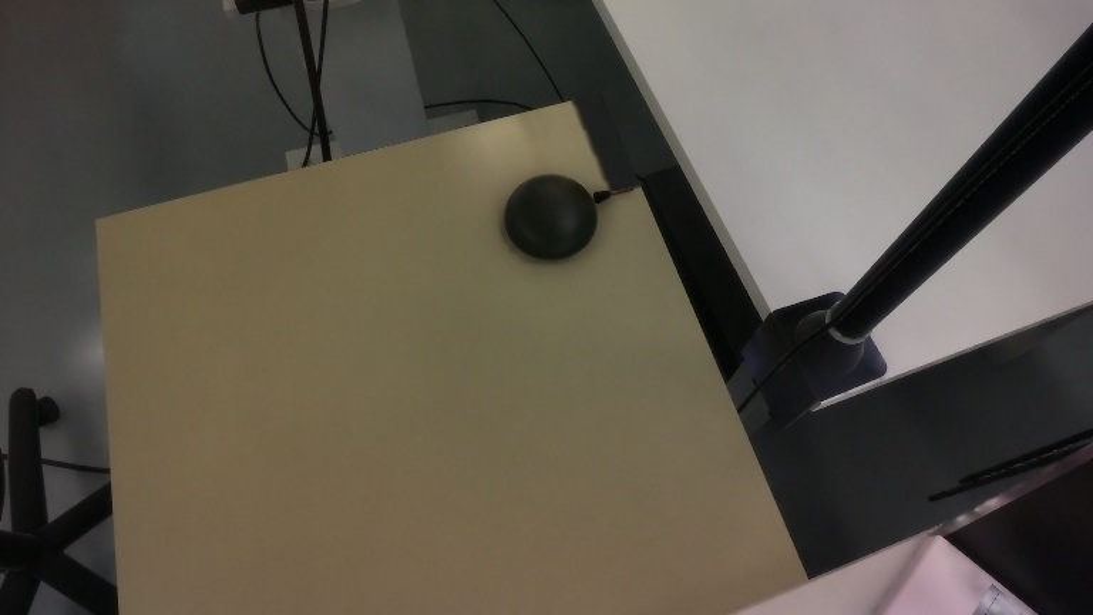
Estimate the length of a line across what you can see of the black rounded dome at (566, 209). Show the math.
True size ≈ 8.0 cm
Opposite edges: (558, 260), (572, 178)
Apparent size = √((572 - 558)² + (260 - 178)²) = 83 px
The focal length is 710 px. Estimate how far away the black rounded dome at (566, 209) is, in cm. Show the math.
Distance = focal length × true size / apparent size = 710 × 8.0 / 83 = 68.4 cm
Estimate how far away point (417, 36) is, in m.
1.674
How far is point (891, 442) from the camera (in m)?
1.282
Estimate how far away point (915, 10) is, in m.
0.686
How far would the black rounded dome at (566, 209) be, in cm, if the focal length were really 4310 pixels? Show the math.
Distance = focal length × true size / apparent size = 4310 × 8.0 / 83 = 415.4 cm
